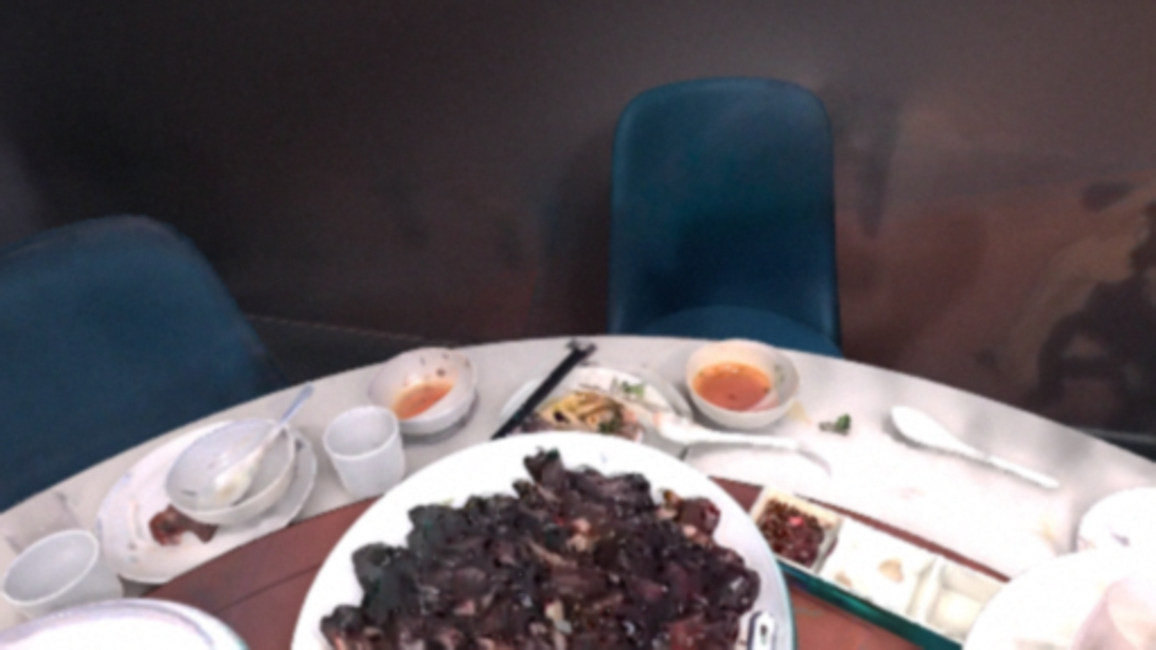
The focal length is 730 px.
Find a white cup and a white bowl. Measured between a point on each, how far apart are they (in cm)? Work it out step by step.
White cup: pixel (360, 438), depth ≈ 76.7 cm
White bowl: pixel (737, 384), depth ≈ 81.8 cm
Difference in the image plane ≈ 40.8 cm
Depth difference = 81.8 - 76.7 = 5.1 cm
Distance = √(difference in the image plane² + depth difference²) = √(40.8² + 5.1²) = 41.1 cm
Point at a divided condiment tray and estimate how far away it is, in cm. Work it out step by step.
Position in the image: (951, 603)
Opposite edges: (849, 613), (883, 533)
Apparent size = √((883 - 849)² + (613 - 533)²) = 87 px
Actual size ≈ 6.9 cm
Depth = focal length · actual size / apparent size = 730 · 6.9 / 87 = 57.9 cm
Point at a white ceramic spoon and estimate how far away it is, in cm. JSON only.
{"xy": [904, 420], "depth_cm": 76.5}
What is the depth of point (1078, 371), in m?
1.60
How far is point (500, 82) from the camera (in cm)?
158.3
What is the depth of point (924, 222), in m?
1.50
